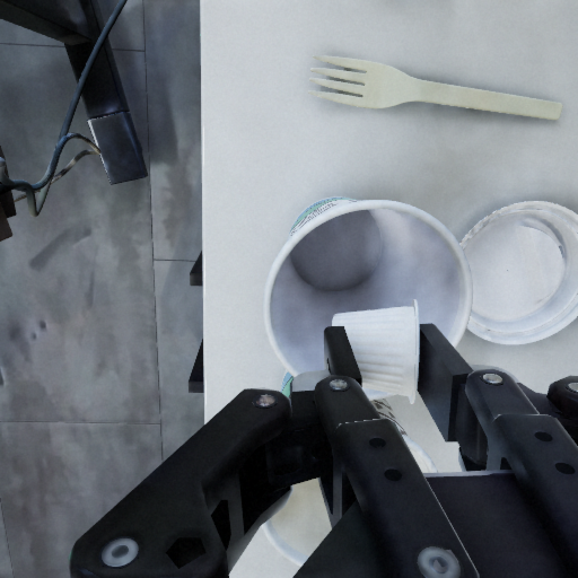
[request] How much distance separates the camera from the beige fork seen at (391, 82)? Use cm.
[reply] Around 28.0 cm
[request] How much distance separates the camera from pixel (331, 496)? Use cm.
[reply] Around 11.7 cm
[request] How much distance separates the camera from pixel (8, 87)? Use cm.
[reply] Around 106.7 cm
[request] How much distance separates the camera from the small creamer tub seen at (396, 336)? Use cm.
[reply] Around 15.9 cm
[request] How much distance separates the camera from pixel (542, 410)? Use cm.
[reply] Around 11.9 cm
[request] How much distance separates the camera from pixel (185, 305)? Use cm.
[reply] Around 123.8 cm
